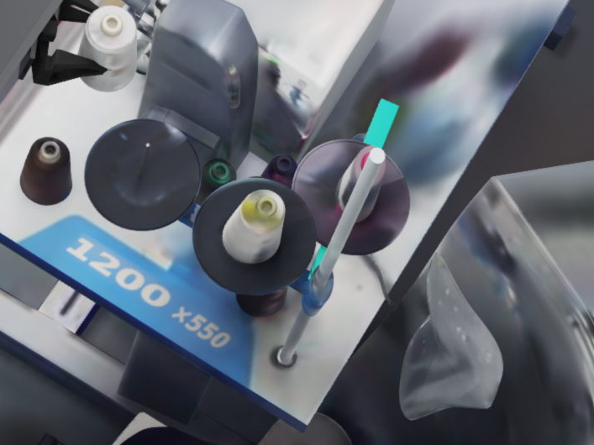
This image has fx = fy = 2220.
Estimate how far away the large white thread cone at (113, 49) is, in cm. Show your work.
Real size ≈ 6.9 cm
Endpoints: (78, 49), (136, 49)
Apparent size = 136 - 78 = 58 px
Depth = focal length * real size / apparent size = 2220 * 6.9 / 58 = 264.1 cm
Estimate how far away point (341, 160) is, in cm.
270.1
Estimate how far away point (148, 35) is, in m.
2.916
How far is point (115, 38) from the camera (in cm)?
255.8
